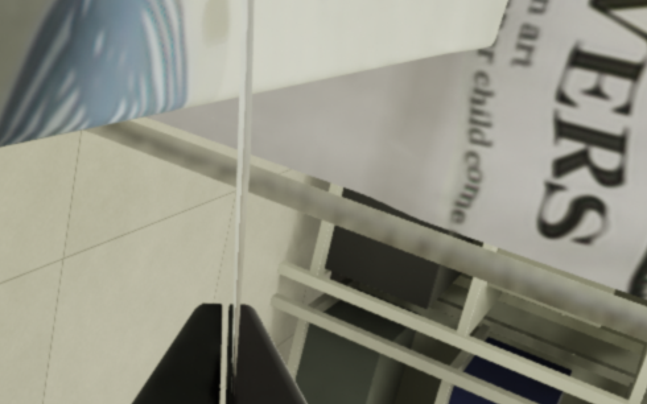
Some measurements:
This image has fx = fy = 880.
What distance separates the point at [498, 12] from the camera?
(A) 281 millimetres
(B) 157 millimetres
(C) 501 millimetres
C
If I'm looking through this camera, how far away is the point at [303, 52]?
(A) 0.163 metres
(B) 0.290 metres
B
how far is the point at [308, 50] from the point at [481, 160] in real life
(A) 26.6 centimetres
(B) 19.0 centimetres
A
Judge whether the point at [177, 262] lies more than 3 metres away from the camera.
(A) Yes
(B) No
B
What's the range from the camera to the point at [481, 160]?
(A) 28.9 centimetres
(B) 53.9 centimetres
B
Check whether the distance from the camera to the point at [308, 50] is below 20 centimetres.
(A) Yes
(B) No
B
